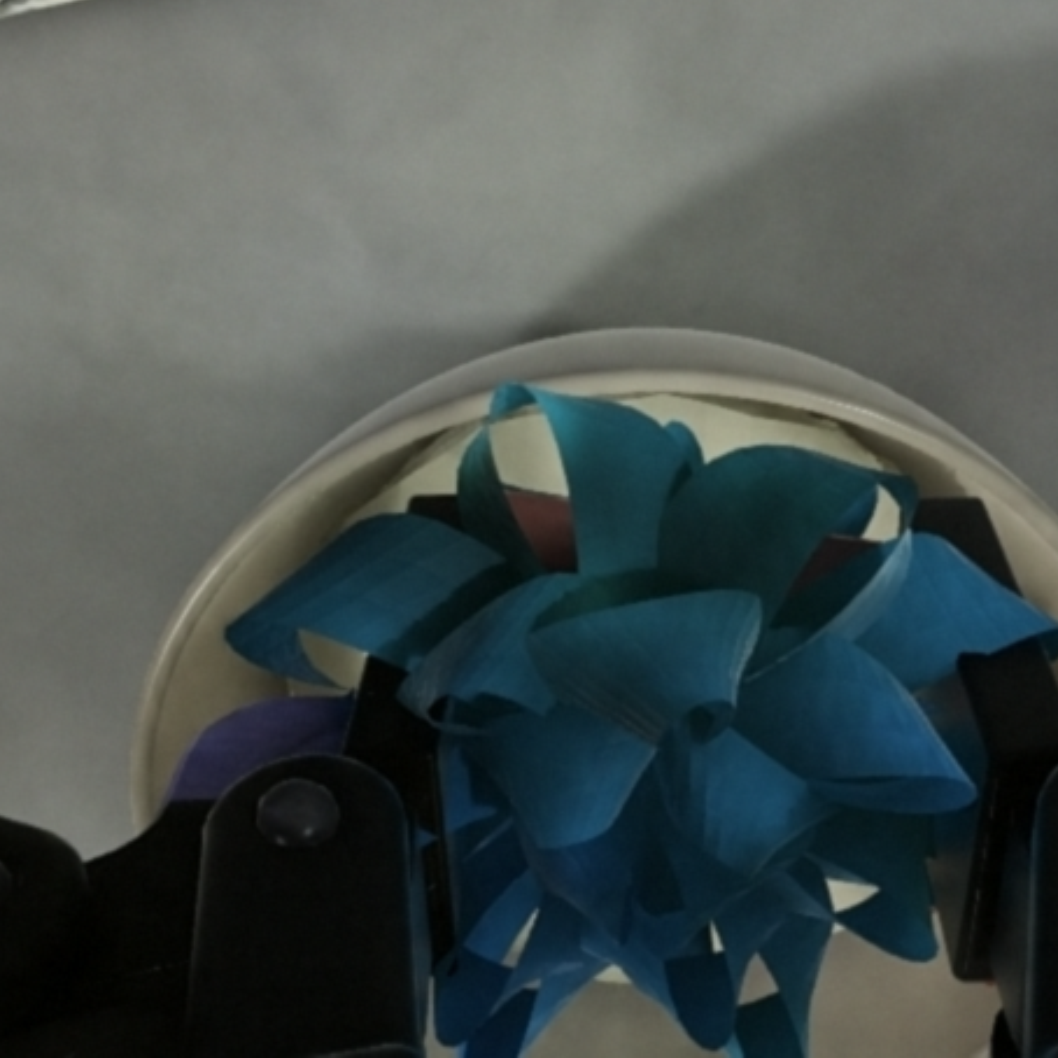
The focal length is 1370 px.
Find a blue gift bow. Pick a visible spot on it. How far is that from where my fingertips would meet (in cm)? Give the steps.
Where the fingertips would meet: pixel (695, 574), depth ~ 12.9 cm
Blue gift bow: pixel (732, 656), depth ~ 8.8 cm
Ahead = object depth - fingertip depth = 8.8 - 12.9 = -4.1 cm
Right of the fingertips ~ 0.1 cm
Down from the fingertips ~ 0.3 cm
Total distance = sqrt(ahead**2 + right**2 + down**2) = sqrt((-4.1)**2 + 0.1**2 + 0.3**2) = 4.1 cm
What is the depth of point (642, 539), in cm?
9.9
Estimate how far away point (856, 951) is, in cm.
25.6
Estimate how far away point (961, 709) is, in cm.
10.0
